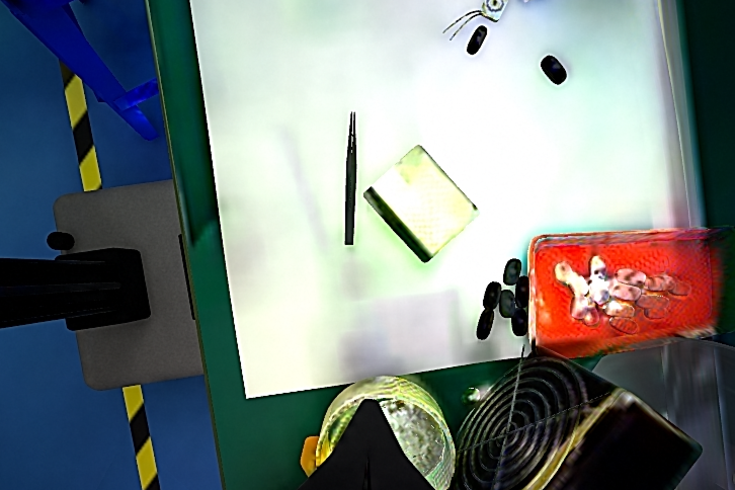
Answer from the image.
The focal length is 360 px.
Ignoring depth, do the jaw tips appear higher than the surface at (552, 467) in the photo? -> Yes.
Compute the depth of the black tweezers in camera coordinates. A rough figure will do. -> 25 cm.
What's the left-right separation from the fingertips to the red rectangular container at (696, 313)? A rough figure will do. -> Right: 24 cm.
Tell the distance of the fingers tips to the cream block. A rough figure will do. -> 17 cm.
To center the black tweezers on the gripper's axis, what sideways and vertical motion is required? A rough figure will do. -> Left: 2 cm, up: 5 cm.
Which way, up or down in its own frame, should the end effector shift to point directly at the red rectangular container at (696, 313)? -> Down.
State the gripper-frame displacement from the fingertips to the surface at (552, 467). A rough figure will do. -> Right: 9 cm, down: 7 cm, forward: 4 cm.
